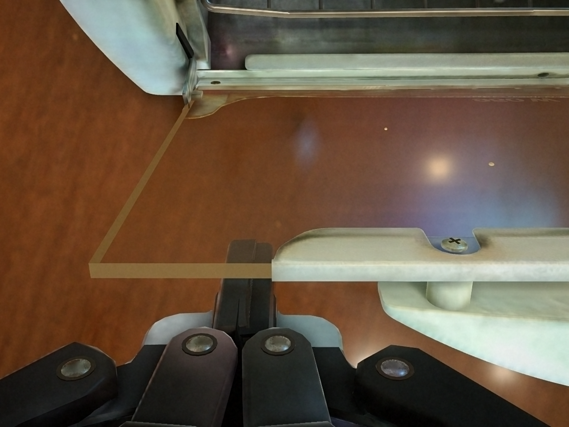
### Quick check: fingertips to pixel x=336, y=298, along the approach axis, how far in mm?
127

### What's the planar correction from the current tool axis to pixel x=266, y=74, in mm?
1 left, 19 up

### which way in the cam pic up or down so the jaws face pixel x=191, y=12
up

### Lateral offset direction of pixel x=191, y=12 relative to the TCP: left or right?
left

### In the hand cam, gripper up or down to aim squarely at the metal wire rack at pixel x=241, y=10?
up

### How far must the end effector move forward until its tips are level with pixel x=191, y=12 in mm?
118

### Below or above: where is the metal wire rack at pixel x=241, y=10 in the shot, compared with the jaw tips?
above

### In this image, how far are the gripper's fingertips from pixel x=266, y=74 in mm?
149

